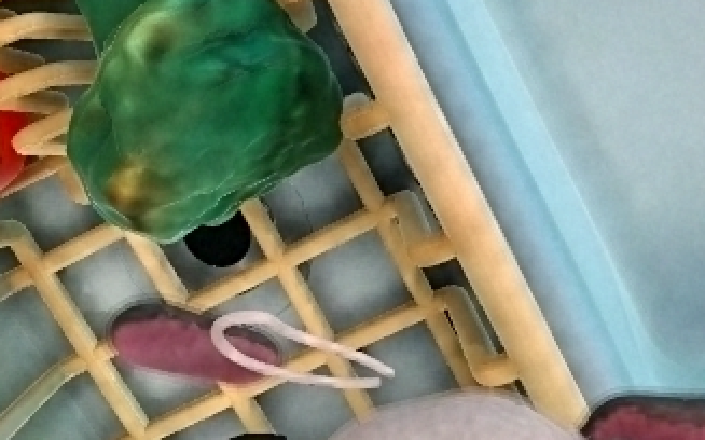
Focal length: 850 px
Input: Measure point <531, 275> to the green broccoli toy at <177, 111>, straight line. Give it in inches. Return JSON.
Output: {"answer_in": 2.6}
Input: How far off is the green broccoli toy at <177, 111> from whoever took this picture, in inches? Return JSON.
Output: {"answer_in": 5.2}
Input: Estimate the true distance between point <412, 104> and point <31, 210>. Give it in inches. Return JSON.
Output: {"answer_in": 4.6}
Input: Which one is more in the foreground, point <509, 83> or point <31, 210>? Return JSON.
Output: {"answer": "point <509, 83>"}
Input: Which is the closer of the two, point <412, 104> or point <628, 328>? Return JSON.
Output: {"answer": "point <412, 104>"}
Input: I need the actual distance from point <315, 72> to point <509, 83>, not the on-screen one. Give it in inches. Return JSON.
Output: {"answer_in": 1.8}
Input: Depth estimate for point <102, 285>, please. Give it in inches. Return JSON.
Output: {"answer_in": 8.5}
